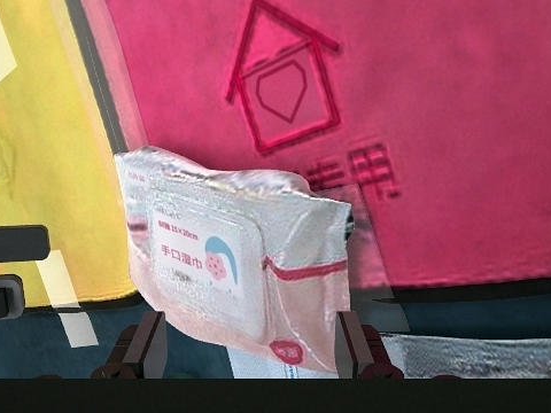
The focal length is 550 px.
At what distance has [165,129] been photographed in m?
0.33

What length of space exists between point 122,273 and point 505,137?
284 mm

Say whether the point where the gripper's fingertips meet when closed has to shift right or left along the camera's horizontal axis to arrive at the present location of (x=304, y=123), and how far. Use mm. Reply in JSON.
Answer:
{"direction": "right", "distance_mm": 23}

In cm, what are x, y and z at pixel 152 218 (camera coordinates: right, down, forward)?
(-6.8, 0.7, 30.1)

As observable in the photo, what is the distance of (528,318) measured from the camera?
0.22 m

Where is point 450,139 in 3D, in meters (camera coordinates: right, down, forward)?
(0.069, -0.027, 0.219)

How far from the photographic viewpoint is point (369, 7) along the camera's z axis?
0.23 meters

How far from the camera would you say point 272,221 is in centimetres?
24.5

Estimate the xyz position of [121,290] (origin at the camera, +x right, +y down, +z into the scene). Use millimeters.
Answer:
(-114, 62, 401)

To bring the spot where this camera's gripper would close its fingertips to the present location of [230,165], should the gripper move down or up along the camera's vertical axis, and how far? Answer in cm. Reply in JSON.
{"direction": "up", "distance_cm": 7.1}

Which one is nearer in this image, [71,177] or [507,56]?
[507,56]

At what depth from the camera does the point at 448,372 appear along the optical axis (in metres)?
0.24

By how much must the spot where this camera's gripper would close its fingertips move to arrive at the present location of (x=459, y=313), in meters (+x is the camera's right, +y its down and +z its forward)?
(0.089, -0.002, 0.032)

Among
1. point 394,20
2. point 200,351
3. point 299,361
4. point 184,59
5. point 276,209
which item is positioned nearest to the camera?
point 394,20

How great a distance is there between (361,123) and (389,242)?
0.06m

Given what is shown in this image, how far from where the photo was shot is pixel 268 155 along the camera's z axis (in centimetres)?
28.1

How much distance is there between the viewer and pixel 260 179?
253 mm

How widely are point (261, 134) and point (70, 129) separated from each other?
0.18 meters

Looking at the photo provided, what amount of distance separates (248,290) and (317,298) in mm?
33

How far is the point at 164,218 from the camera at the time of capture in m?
0.29

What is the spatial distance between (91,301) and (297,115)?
0.858 ft

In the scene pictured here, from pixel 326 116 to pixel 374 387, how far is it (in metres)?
0.21

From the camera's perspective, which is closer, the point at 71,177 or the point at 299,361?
the point at 299,361

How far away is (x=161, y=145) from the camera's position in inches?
13.12

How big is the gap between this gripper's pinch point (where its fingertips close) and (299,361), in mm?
67

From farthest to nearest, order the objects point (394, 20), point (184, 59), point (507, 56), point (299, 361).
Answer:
point (184, 59)
point (299, 361)
point (394, 20)
point (507, 56)

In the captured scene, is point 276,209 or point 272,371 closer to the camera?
point 276,209
